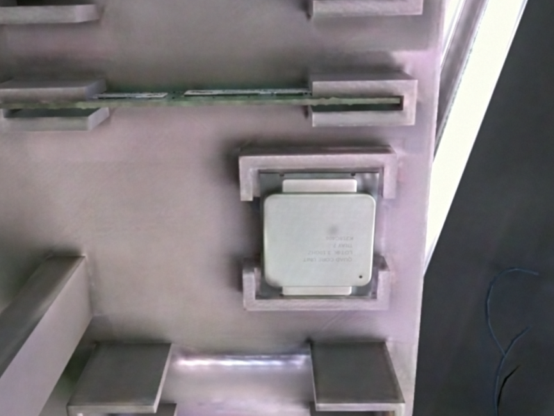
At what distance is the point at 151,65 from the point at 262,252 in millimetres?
83

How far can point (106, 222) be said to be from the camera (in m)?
0.233

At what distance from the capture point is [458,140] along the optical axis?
0.230 meters

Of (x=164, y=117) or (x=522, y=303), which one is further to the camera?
(x=522, y=303)

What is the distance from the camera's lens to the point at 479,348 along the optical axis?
1.252m

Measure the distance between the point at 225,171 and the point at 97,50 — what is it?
6.6 cm

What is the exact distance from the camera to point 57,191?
0.747ft

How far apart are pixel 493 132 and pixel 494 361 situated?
51.8cm

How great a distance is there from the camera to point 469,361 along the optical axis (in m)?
1.265

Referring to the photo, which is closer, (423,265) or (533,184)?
(423,265)

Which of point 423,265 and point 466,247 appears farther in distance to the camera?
point 466,247

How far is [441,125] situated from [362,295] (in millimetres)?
75

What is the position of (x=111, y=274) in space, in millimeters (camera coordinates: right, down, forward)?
(-70, 28, 241)

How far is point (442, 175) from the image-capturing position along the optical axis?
0.770ft

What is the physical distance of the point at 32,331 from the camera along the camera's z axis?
186 millimetres

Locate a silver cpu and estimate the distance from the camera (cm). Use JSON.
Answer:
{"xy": [299, 222], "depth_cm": 21.6}

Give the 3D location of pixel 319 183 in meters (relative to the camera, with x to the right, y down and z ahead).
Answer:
(0.016, -0.009, 0.213)

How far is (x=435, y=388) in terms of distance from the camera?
4.230 feet

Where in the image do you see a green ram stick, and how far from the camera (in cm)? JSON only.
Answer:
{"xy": [143, 100], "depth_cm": 19.1}
